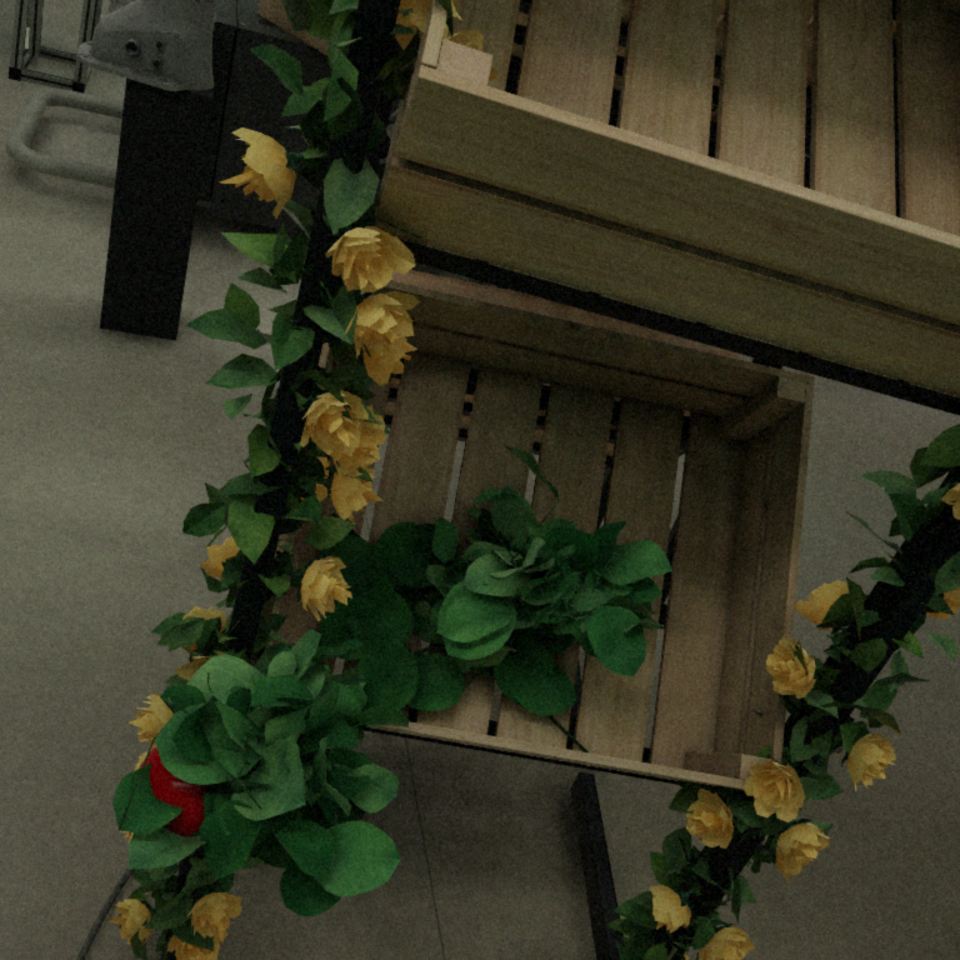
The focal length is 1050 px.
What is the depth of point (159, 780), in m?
0.683
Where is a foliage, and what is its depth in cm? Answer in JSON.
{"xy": [223, 723], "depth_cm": 67.6}
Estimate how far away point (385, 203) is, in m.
0.605
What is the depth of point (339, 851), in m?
0.696
